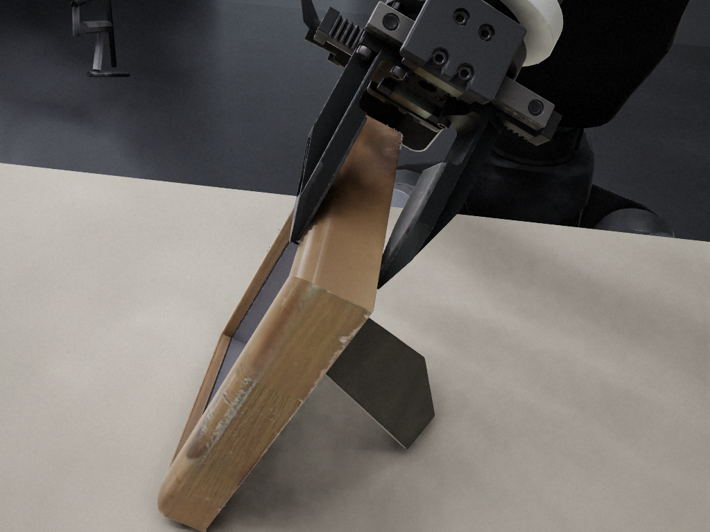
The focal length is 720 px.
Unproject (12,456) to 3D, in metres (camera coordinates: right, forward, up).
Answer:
(-0.174, 0.367, -0.097)

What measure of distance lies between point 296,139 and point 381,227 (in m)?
1.95

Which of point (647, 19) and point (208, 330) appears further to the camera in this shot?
point (647, 19)

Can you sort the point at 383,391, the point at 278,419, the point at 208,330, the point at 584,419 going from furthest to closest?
the point at 208,330, the point at 584,419, the point at 383,391, the point at 278,419

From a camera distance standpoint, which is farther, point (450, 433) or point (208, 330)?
point (208, 330)

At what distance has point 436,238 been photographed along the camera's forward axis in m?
0.53

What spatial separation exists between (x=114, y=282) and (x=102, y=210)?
0.09 meters

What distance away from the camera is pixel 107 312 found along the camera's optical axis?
451mm

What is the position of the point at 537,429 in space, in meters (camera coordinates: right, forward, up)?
(0.101, 0.397, -0.090)

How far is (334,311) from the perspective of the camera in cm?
23.8

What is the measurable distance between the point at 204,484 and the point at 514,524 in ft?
0.50

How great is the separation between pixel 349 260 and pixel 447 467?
0.567 feet

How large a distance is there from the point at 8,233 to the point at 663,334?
0.45 meters

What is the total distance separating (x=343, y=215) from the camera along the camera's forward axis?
0.867 feet

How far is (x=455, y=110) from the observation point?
0.28 metres

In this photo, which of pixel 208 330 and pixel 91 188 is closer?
pixel 208 330

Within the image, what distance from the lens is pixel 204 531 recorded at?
0.34m

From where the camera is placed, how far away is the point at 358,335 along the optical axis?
0.33 meters

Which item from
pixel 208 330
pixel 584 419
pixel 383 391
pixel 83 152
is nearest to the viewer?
pixel 383 391

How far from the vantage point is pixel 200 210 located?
1.775 ft

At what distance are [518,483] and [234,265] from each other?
0.24 metres

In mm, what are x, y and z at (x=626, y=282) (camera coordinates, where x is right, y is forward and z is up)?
(188, 500, -12)

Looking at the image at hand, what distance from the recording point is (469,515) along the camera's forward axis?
354 mm
